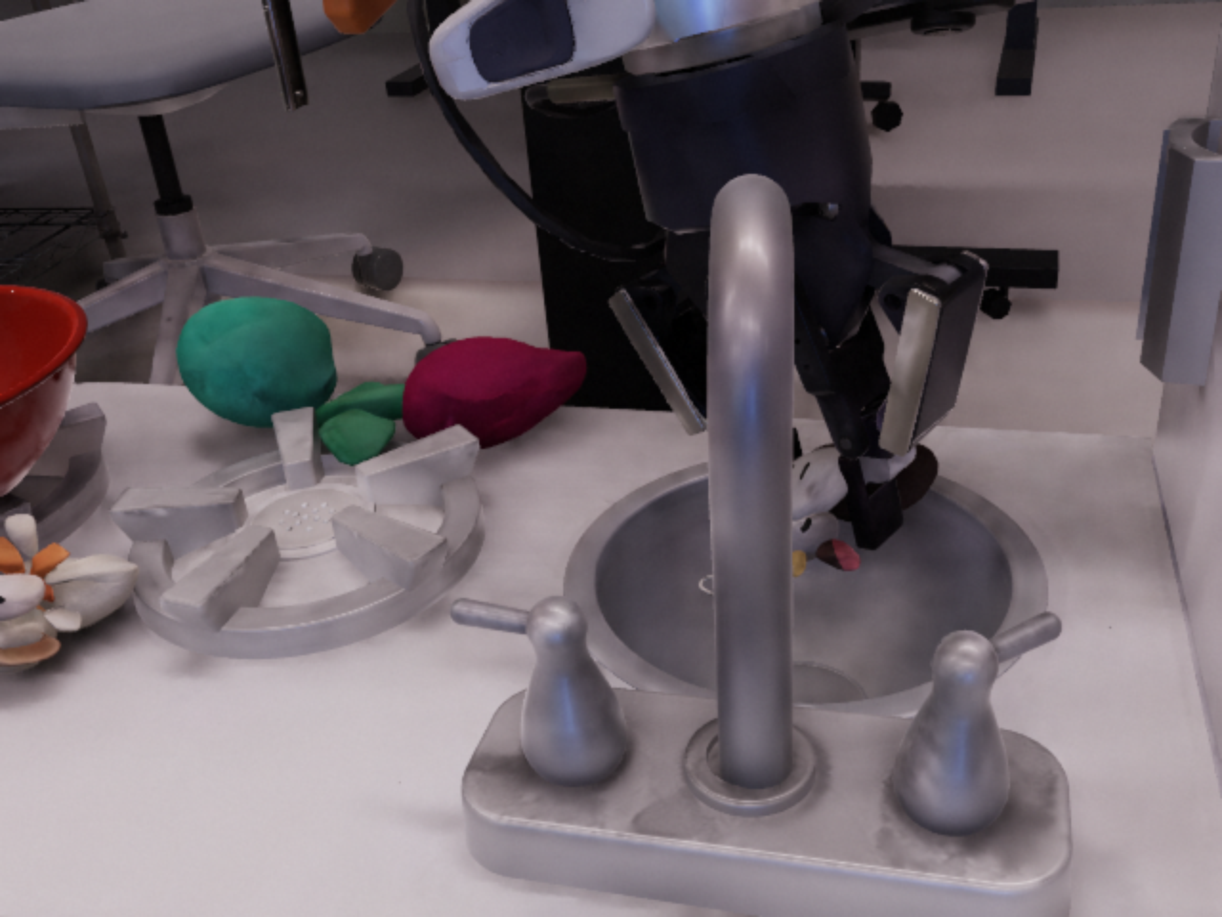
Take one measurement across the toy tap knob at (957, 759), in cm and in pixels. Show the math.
Real span ~ 5.1 cm
Edge pixels: (934, 832), (997, 634)
Apparent span = sqrt((997 - 934)**2 + (832 - 634)**2) = 208 px
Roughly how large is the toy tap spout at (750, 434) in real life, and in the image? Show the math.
Real span ~ 15.1 cm
Edge pixels: (750, 174), (750, 789)
Apparent span = 789 - 174 = 615 px
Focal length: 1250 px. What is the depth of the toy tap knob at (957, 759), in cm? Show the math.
Distance = focal length * real span / apparent span = 1250 * 5.1 / 208 = 30.6 cm
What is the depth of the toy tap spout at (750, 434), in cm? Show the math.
Distance = focal length * real span / apparent span = 1250 * 15.1 / 615 = 30.7 cm
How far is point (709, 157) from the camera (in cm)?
36.8
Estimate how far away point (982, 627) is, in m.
0.445
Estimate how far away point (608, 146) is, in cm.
72.0
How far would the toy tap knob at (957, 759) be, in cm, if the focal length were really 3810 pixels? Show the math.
Distance = focal length * real span / apparent span = 3810 * 5.1 / 208 = 93.4 cm
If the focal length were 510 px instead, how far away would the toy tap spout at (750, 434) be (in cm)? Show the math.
Distance = focal length * real span / apparent span = 510 * 15.1 / 615 = 12.5 cm
